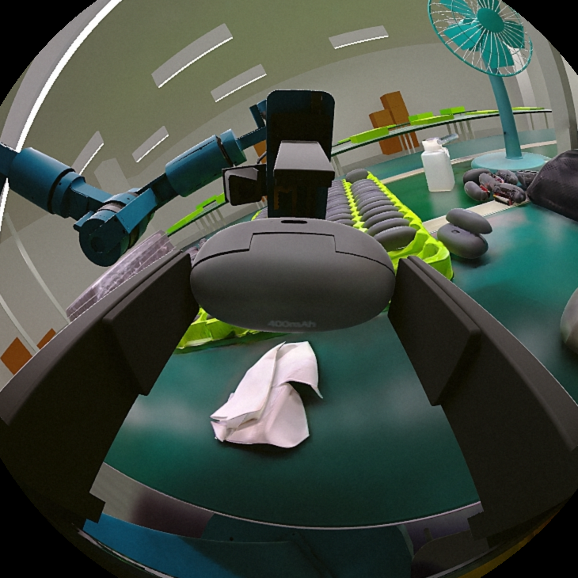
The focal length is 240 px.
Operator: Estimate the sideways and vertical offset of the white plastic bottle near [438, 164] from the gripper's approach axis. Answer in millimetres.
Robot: Right: 262 mm / up: 82 mm.
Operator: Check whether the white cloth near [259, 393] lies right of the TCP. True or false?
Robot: False.
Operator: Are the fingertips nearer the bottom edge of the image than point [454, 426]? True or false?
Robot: False.
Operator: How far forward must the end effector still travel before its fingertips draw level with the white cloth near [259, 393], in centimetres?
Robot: 5.2 cm.
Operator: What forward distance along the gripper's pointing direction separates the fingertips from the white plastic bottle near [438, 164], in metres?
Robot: 0.357 m.
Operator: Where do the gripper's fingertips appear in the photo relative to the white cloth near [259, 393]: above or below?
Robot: Above.
